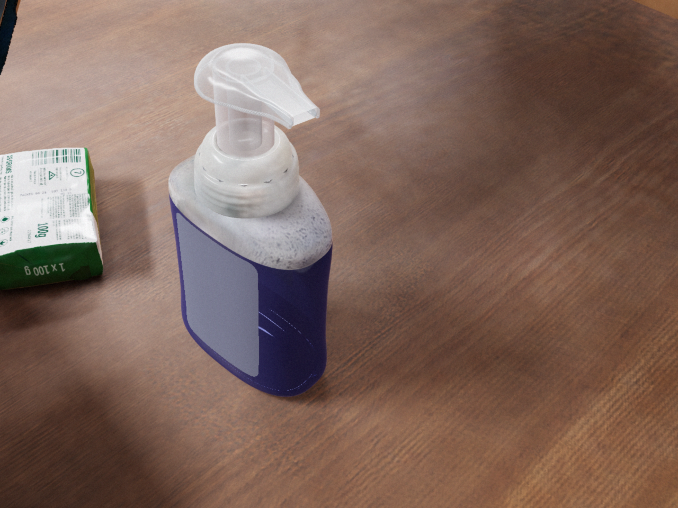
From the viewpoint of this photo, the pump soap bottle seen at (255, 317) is 334 mm away.
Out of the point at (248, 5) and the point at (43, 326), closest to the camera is the point at (43, 326).
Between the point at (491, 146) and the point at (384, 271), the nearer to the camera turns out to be the point at (384, 271).
